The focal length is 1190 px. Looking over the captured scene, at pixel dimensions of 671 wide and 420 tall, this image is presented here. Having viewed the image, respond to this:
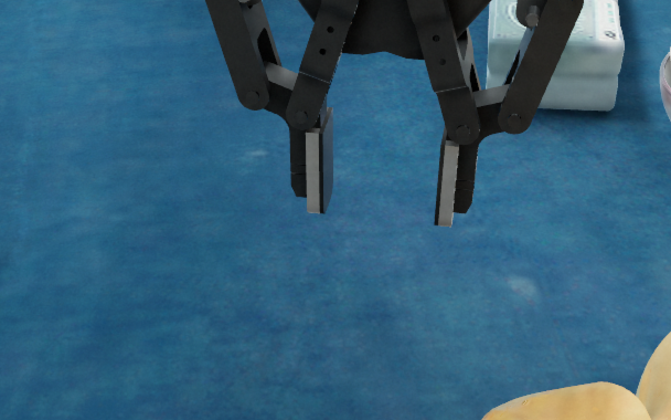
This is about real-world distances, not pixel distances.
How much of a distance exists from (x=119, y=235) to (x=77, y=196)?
0.145 ft

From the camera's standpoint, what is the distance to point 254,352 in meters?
0.540

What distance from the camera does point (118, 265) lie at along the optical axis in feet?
1.936

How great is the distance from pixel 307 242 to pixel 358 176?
0.063m

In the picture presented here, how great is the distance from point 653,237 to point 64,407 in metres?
0.300

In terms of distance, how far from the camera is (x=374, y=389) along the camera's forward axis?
519mm

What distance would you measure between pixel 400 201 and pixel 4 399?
22.6 cm

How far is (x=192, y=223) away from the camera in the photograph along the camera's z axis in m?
0.616

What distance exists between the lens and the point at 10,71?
741mm

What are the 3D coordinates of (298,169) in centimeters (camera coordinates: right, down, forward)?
(-1.4, -1.6, 46.0)

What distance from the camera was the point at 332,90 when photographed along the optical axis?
717 mm

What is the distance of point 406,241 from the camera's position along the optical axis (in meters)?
0.601

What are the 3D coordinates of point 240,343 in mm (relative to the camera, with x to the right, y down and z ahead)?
(-44, 61, 544)

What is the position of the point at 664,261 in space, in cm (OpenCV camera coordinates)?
(16.3, 2.5, 58.4)

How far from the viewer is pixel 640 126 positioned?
2.231ft

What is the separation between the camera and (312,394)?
1.699 ft

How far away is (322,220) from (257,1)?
0.205m

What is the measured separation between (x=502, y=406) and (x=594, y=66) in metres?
0.319
